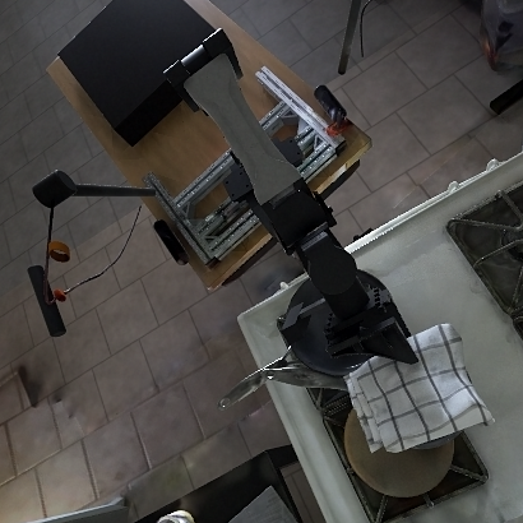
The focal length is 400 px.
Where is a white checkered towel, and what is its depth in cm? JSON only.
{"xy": [405, 408], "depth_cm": 57.5}
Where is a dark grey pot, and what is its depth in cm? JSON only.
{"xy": [306, 375], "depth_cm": 65.3}
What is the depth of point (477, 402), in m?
0.515
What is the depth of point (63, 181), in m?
0.717
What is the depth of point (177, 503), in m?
0.998
